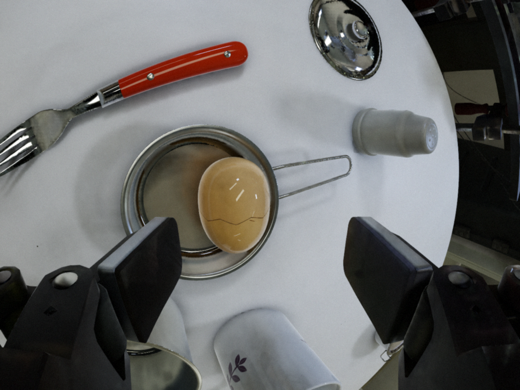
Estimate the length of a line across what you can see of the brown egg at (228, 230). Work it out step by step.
Physical size ≈ 3.6 cm
Edges: (205, 232), (265, 229)
Apparent size = √((265 - 205)² + (232 - 229)²) = 60 px
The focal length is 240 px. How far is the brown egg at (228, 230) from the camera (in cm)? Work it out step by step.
Depth = focal length × physical size / apparent size = 240 × 3.6 / 60 = 14.4 cm
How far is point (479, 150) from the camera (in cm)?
105.6
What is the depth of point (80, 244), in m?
0.134
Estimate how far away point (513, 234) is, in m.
0.714
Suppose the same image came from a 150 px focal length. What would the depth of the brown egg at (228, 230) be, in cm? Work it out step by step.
Depth = focal length × physical size / apparent size = 150 × 3.6 / 60 = 9.0 cm
